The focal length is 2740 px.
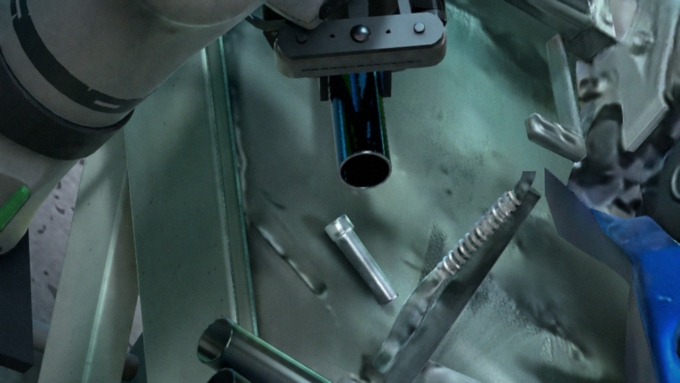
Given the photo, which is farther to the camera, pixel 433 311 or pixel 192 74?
pixel 192 74

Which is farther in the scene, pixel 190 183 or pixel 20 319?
pixel 190 183

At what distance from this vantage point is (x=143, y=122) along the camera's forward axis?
2.189 m

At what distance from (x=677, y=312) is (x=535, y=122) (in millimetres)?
171

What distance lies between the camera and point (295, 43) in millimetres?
1940

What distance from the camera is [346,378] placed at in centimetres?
204.1

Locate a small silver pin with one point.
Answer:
(372, 277)

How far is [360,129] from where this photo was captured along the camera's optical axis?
2071 mm

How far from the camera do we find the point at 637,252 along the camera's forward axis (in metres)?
1.791

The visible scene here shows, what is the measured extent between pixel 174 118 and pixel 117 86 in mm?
445

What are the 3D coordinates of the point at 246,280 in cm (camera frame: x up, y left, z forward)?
(-6.5, 6.9, 200.9)

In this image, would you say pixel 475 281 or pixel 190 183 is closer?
pixel 475 281

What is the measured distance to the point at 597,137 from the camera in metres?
1.910

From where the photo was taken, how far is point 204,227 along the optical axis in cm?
207.2

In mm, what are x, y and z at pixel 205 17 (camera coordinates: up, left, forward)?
(100, 77, 1575)

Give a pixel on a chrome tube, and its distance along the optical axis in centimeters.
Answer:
(370,170), 209.4 centimeters

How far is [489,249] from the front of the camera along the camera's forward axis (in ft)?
6.458

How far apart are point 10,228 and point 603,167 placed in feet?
1.370

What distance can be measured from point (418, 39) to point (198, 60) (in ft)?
0.891
